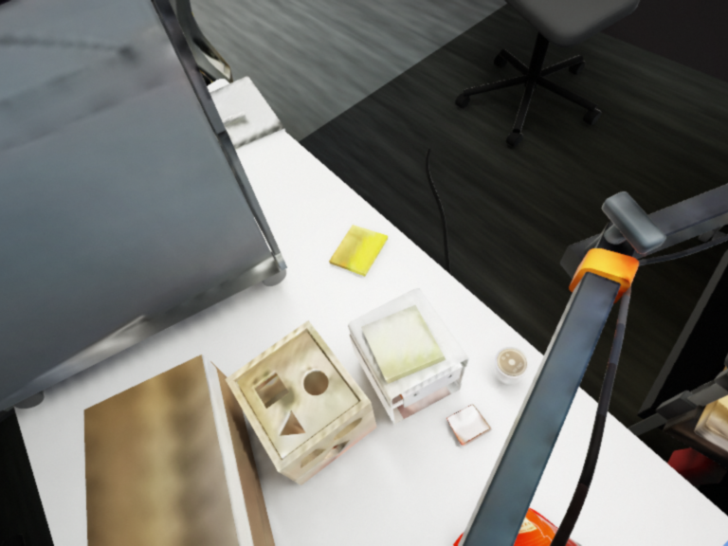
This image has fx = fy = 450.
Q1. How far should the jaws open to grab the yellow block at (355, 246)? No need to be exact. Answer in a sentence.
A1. The yellow block at (355, 246) measures 8 centimeters across.

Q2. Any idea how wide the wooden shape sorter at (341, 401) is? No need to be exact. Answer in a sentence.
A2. The wooden shape sorter at (341, 401) measures 12 centimeters across.

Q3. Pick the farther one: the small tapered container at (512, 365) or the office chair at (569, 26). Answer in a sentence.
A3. Of the two, the small tapered container at (512, 365) and the office chair at (569, 26), the farther is the office chair.

